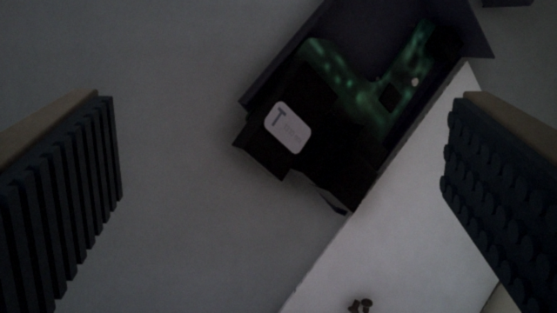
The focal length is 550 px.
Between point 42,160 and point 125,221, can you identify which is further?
point 125,221

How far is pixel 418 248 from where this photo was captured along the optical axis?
26.7 centimetres

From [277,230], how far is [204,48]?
78 mm

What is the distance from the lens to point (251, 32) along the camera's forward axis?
195 mm

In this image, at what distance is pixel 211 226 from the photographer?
20.1 cm

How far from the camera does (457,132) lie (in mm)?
90

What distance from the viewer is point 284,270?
0.225 meters

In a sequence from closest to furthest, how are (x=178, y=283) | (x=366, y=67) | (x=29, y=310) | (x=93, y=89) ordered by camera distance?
(x=29, y=310), (x=93, y=89), (x=178, y=283), (x=366, y=67)

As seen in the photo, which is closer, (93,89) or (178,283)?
(93,89)

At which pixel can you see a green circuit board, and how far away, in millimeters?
[339,117], 218 millimeters

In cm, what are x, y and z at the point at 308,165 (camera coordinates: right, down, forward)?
(1.1, 0.3, 20.0)

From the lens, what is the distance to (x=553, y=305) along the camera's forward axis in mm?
61

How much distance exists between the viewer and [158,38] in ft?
0.577

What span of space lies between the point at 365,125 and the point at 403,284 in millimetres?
89

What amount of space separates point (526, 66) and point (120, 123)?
8.79 inches

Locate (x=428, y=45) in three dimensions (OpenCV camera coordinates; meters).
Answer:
(0.065, -0.048, 0.235)

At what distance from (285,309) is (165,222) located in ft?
0.225

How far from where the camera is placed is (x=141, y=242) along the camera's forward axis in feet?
0.610
